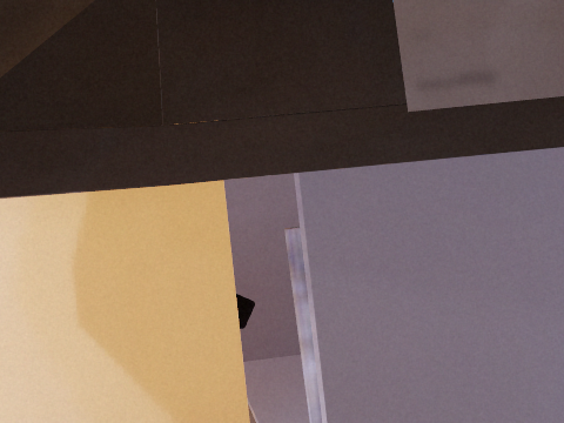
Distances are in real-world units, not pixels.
line length pixel (x=24, y=119) to pixel (x=187, y=394): 15.4 cm
Euclidean pixel (x=44, y=52)–pixel (x=125, y=295): 12.3 cm
distance from pixel (x=40, y=314) to pixel (x=78, y=241): 4.0 cm
lens-to-pixel (x=112, y=263) distance: 41.8 cm
